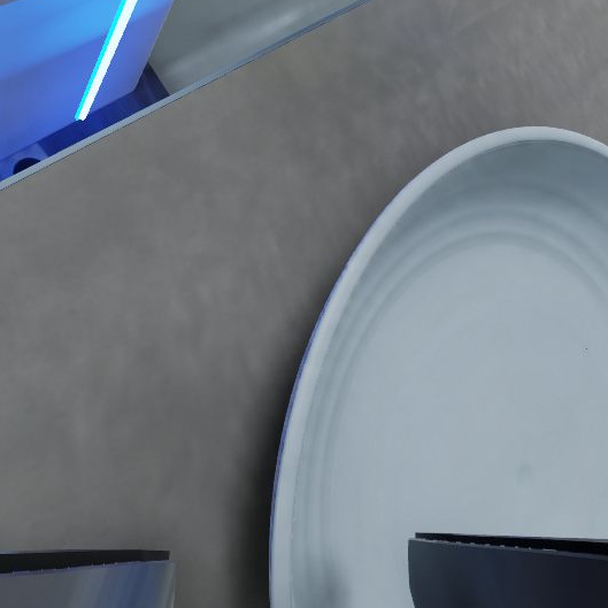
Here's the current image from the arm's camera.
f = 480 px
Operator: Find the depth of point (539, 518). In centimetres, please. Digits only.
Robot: 14.8
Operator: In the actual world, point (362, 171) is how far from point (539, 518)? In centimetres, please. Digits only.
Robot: 11.9
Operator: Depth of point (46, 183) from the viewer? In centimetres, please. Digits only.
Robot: 9.1
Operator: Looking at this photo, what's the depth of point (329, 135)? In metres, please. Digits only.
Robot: 0.127
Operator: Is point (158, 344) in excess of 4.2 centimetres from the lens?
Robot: yes
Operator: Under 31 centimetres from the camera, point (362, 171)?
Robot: yes
